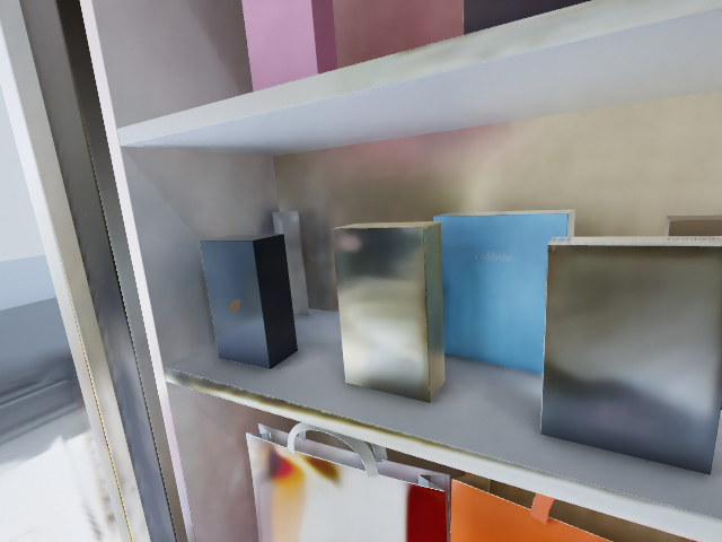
The shiny perfume box @ (404, 328) — depth? Measure in centimetres. Leave out the unit.
Answer:
27.3
Which has the lower depth value, pixel (644, 313) or pixel (168, 519)?
Answer:
pixel (644, 313)
I need the actual distance from pixel (666, 426) to pixel (382, 246), not the on-screen one. Measure in centimetres. Leave out the unit.
Answer:
19.6
Need the farther of the silver box @ (605, 346) and the dark blue box @ (247, 315) from the camera.
Answer:
dark blue box
Relative to the camera, is pixel (414, 516) nearer than pixel (247, 99)?
Answer:
no
Depth order question: does pixel (674, 369) come after pixel (382, 246) going away from the camera?
Answer:
no
